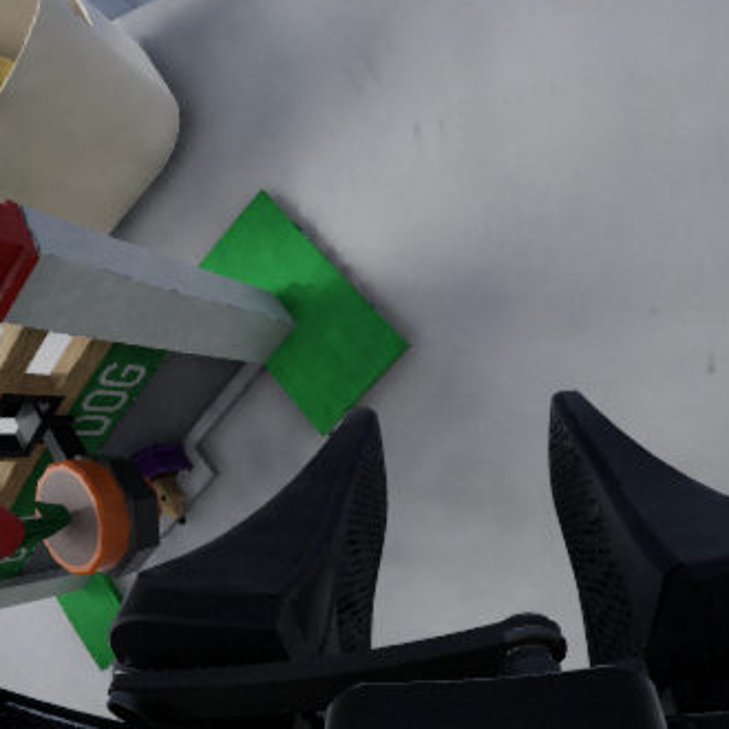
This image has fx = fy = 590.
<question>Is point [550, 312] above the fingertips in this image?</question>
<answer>Yes</answer>
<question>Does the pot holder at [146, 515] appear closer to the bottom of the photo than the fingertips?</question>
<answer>Yes</answer>
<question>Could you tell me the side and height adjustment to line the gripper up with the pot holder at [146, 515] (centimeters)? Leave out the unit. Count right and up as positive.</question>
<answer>(-12.0, -7.7)</answer>
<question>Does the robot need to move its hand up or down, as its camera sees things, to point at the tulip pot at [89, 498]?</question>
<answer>down</answer>
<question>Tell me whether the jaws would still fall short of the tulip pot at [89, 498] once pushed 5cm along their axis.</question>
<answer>No</answer>
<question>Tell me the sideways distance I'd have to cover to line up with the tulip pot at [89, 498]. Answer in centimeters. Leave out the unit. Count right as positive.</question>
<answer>-13.5</answer>
